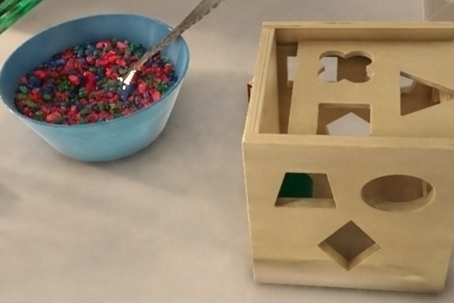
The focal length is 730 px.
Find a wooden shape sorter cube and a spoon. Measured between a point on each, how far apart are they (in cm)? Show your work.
Wooden shape sorter cube: pixel (385, 218), depth ≈ 49.2 cm
Spoon: pixel (202, 10), depth ≈ 69.1 cm
Gap in the image plane ≈ 23.1 cm
Depth gap = 69.1 − 49.2 = 19.9 cm
Straight-line distance = √(gap in the image plane² + depth gap²) = √(23.1² + 19.9²) = 30.5 cm
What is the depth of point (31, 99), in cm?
66.9
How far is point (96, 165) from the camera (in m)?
0.68
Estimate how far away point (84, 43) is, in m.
0.74
